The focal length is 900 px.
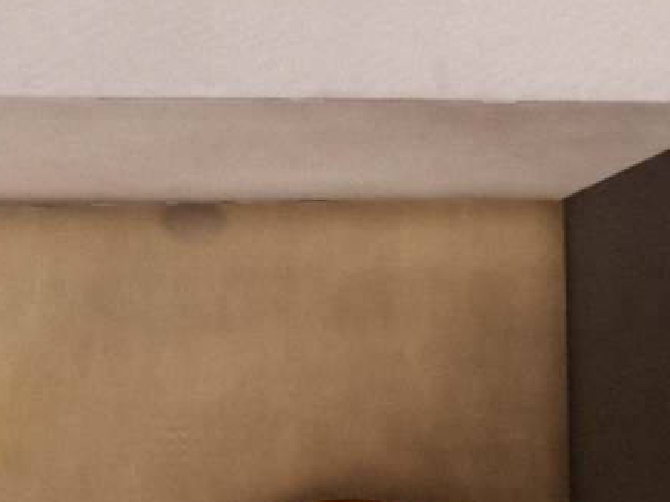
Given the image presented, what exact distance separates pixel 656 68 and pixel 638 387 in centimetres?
6.6

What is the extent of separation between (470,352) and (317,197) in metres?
0.049

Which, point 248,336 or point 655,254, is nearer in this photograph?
point 655,254

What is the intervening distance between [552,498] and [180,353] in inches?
3.50

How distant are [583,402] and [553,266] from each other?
0.032m

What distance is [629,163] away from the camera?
0.159 m

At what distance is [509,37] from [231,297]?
0.107m

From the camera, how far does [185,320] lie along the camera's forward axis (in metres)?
0.202

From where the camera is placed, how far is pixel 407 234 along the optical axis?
0.204 meters

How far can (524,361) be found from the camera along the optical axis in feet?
0.661

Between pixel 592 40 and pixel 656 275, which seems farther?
pixel 656 275

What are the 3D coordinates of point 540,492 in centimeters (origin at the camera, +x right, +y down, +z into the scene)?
(4.6, 5.4, 19.9)

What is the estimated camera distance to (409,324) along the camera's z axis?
0.202 m

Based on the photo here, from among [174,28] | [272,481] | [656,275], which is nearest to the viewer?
[174,28]

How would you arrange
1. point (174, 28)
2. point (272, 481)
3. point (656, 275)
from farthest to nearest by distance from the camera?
point (272, 481)
point (656, 275)
point (174, 28)

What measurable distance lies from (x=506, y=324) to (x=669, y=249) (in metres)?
0.062

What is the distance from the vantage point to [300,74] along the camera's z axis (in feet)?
0.367

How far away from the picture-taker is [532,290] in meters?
0.203

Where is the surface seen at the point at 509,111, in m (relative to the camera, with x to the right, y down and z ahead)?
(0.023, -0.018, 0.119)

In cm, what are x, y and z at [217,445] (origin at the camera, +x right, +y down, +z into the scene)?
(-2.6, 4.3, 20.0)

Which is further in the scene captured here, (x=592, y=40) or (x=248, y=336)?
(x=248, y=336)

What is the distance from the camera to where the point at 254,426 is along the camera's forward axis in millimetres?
200

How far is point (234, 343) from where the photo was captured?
20.2cm
